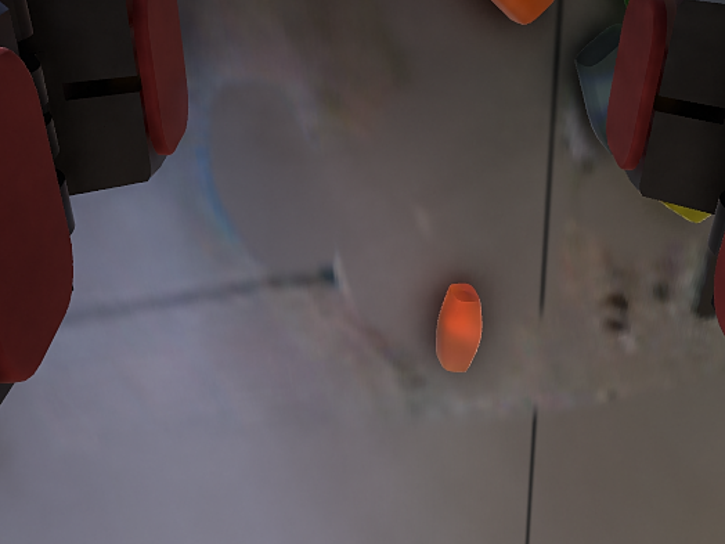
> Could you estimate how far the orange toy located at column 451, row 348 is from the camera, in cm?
23.7
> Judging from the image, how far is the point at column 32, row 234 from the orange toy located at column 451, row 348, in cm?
17.0
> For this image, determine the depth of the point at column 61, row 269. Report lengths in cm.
9.3
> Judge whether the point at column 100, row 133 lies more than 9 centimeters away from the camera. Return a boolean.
True
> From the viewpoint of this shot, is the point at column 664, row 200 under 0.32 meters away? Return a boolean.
True
